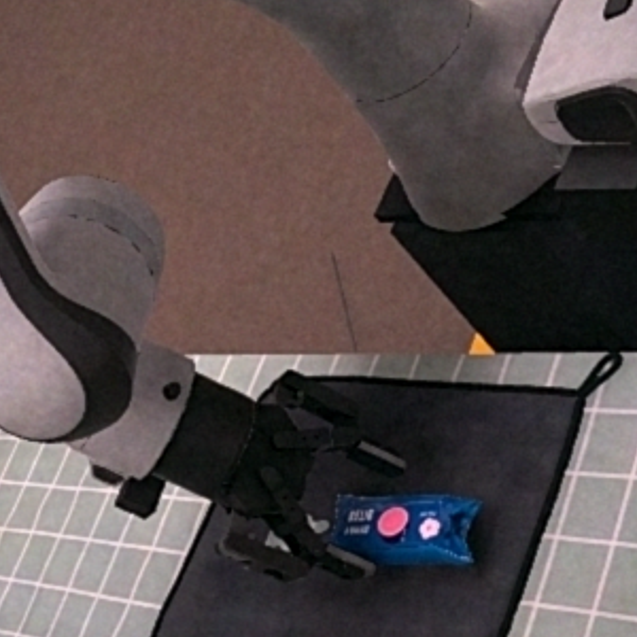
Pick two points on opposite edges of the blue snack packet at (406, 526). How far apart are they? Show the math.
Actual size ≈ 4.5 cm
Opposite edges: (406, 496), (406, 564)
Size in pixels = 564 - 496 = 68 px
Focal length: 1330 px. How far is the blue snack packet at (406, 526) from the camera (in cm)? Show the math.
Depth = focal length × actual size / size in pixels = 1330 × 4.5 / 68 = 88.0 cm
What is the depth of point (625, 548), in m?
0.820
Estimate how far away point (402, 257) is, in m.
2.175
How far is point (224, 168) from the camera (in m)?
2.625
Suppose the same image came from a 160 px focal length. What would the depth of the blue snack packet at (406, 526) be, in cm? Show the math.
Depth = focal length × actual size / size in pixels = 160 × 4.5 / 68 = 10.6 cm
